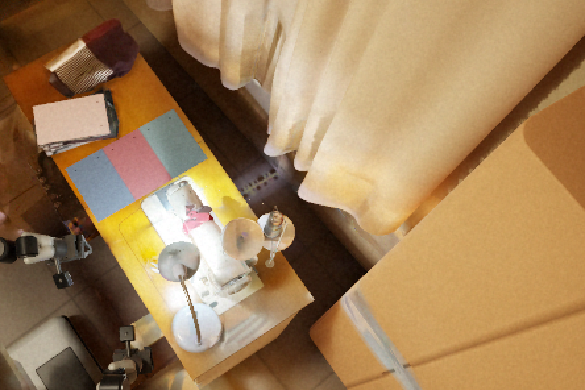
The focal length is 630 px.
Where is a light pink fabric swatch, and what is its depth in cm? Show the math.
Pixel: (91, 123)
Endpoints: (35, 124), (106, 113)
Size in the image = sqrt((106 - 35)**2 + (124 - 113)**2) = 72 px
True size ~ 22.3 cm
Distance = focal length * true size / size in the image = 630 * 22.3 / 72 = 195.1 cm
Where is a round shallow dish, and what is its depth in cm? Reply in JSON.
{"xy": [239, 245], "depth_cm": 166.4}
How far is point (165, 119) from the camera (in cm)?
204.1
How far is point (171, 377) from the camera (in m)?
2.164
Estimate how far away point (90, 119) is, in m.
2.002
